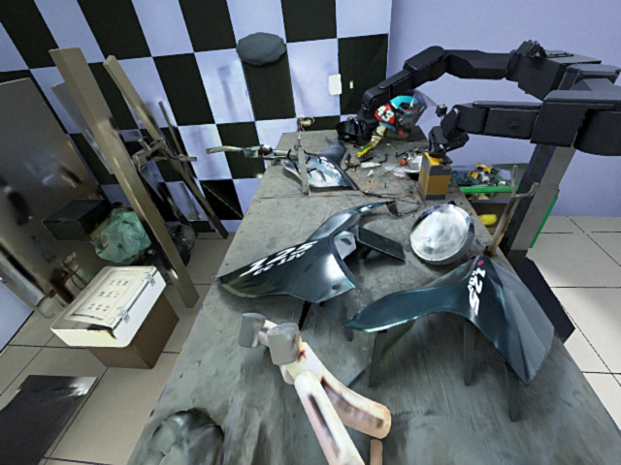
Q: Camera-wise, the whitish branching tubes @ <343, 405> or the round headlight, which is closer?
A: whitish branching tubes
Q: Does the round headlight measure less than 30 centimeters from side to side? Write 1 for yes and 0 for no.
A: 1
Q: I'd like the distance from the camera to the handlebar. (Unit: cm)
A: 134.6
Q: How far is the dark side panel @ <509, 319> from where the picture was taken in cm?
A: 53.0
